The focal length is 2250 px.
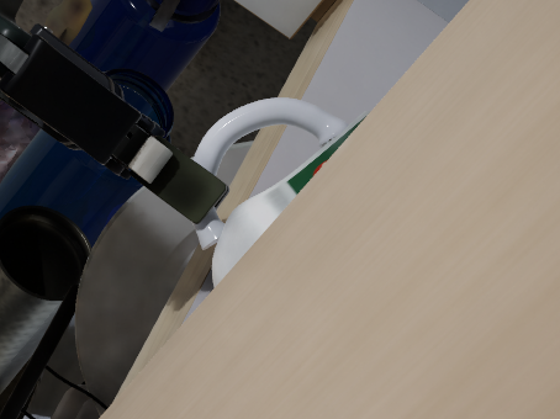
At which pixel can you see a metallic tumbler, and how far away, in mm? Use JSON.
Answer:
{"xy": [12, 265], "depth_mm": 1654}

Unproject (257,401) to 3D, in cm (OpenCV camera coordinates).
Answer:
(-0.6, 4.9, 58.1)

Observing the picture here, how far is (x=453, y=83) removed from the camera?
60.5 centimetres

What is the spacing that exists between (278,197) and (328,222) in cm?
29.5

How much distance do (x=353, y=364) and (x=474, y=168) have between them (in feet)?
0.175

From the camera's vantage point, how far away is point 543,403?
0.357m

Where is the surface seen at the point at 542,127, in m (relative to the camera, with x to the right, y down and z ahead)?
(0.056, -0.017, 0.476)

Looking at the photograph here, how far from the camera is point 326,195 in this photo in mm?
685

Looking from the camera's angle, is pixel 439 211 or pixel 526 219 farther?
pixel 439 211

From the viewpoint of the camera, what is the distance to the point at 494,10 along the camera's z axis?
617mm

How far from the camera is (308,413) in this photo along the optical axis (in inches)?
20.20

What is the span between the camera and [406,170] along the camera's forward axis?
0.589 m

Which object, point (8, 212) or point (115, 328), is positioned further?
point (8, 212)

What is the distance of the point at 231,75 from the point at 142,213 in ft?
1.680

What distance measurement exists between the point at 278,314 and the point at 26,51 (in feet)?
1.121

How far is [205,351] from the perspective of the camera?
71.3 centimetres

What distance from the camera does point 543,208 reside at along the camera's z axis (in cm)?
43.3

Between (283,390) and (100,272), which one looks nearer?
(283,390)
